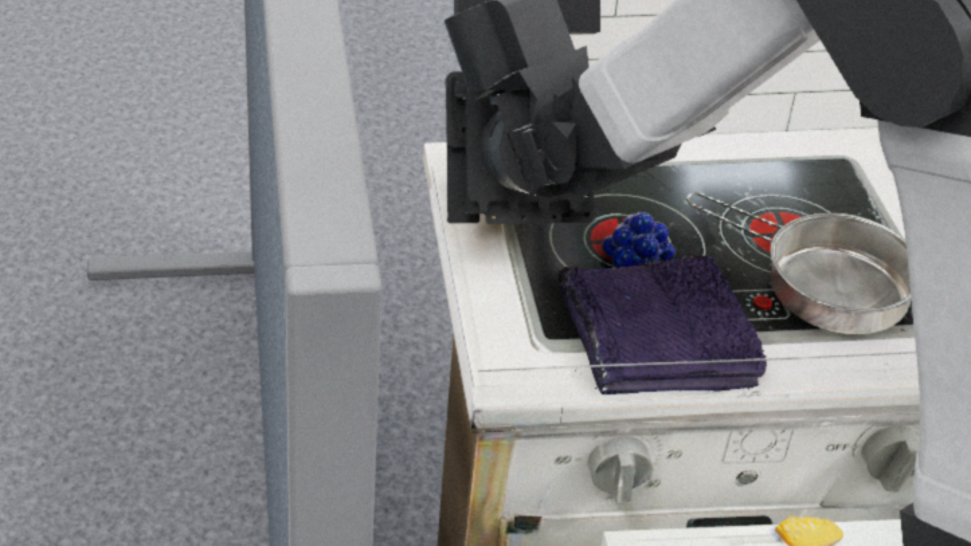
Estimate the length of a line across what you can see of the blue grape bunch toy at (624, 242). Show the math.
Actual span ≈ 4.7 cm
Edges: (601, 248), (668, 231)
Apparent span = sqrt((668 - 601)^2 + (248 - 231)^2) = 69 px
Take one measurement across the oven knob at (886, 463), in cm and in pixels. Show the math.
Actual span ≈ 4.2 cm
Edges: (883, 486), (893, 426)
Apparent span = sqrt((893 - 883)^2 + (486 - 426)^2) = 61 px
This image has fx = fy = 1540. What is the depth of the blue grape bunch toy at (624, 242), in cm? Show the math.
Depth = focal length * actual span / apparent span = 1540 * 4.7 / 69 = 104.9 cm
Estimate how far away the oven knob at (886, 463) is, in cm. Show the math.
Depth = focal length * actual span / apparent span = 1540 * 4.2 / 61 = 106.0 cm
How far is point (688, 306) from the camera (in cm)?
100.9
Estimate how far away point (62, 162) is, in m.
2.235
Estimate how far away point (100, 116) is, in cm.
232.9
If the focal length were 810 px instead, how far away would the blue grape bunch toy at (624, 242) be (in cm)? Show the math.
Depth = focal length * actual span / apparent span = 810 * 4.7 / 69 = 55.2 cm
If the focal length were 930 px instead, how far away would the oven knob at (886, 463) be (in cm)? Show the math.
Depth = focal length * actual span / apparent span = 930 * 4.2 / 61 = 64.0 cm
